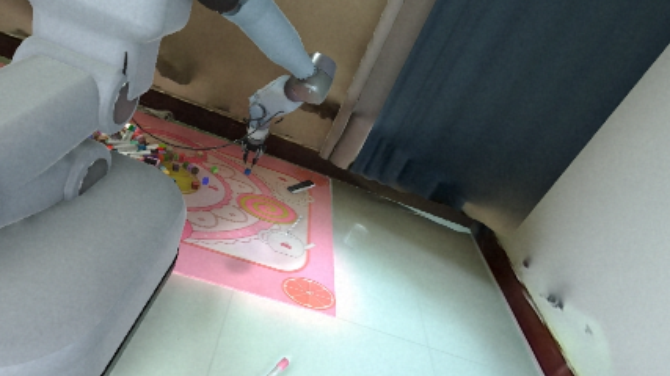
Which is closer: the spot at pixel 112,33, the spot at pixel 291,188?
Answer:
spot at pixel 112,33
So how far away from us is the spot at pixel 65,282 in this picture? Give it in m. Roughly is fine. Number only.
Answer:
0.59
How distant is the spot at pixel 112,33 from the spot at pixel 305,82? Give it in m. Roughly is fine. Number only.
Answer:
0.43
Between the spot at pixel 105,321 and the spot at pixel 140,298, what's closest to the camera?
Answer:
spot at pixel 105,321
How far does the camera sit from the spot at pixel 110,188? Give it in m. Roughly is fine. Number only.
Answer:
0.79
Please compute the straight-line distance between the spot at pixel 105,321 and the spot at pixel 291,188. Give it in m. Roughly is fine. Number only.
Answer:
1.01
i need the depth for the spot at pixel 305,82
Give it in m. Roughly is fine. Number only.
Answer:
0.95
